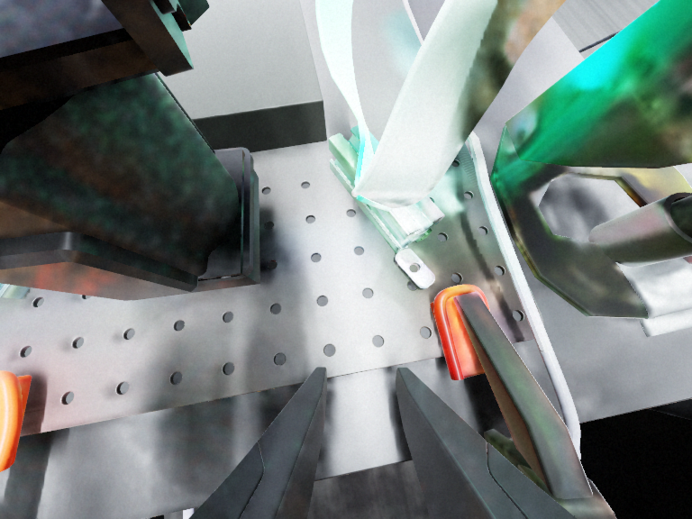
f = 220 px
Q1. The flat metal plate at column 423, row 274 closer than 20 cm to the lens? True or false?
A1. True.

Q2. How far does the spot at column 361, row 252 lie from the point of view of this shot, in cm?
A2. Around 13.0 cm.

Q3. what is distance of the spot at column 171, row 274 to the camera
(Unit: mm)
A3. Around 70 mm.

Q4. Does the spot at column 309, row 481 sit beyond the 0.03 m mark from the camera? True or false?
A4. True.

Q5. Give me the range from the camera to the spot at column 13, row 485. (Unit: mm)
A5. Around 105 mm.

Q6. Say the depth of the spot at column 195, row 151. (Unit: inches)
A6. Around 2.7 in.

